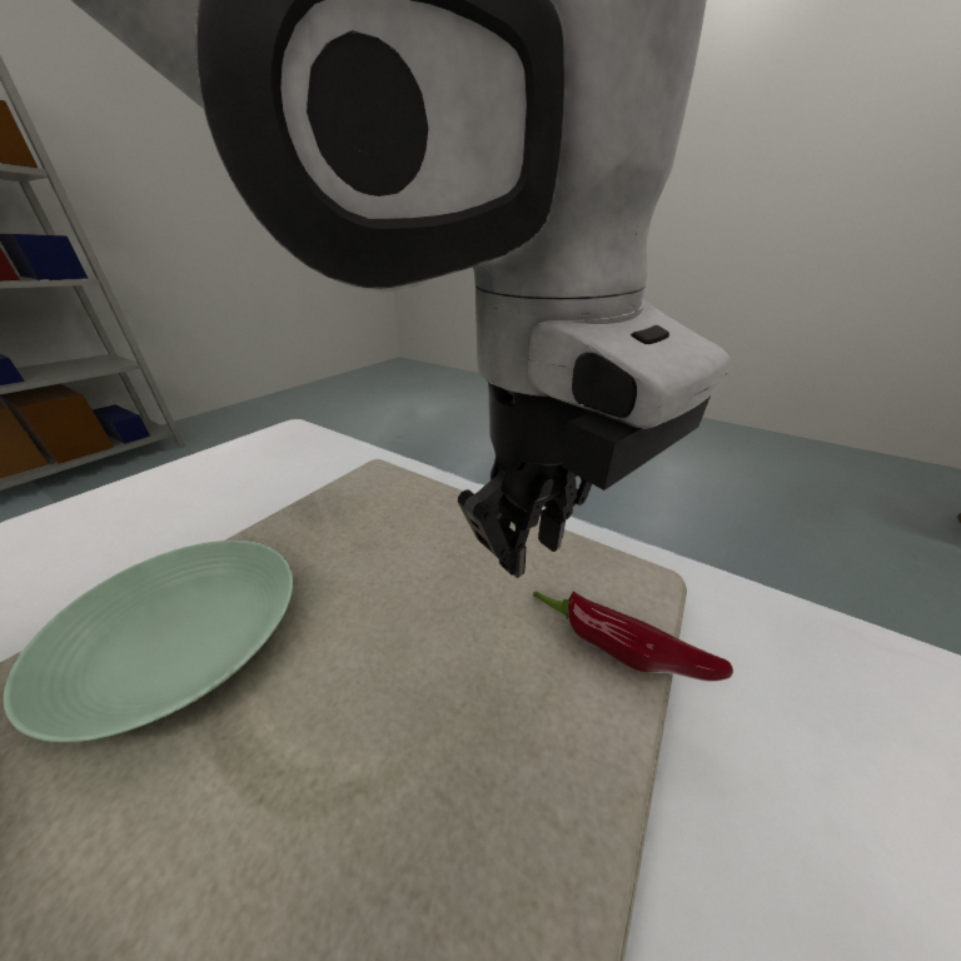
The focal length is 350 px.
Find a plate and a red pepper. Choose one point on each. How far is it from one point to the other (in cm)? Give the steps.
Plate: at (66, 685), depth: about 28.1 cm
Red pepper: at (628, 638), depth: about 30.4 cm
Difference across the image: about 45.6 cm
Depth difference = 30.4 - 28.1 = 2.3 cm
Distance = sqrt(difference across the image^2 + depth difference^2) = sqrt(45.6^2 + 2.3^2) = 45.7 cm
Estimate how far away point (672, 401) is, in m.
0.142
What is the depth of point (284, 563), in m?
0.368
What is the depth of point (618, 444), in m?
0.149
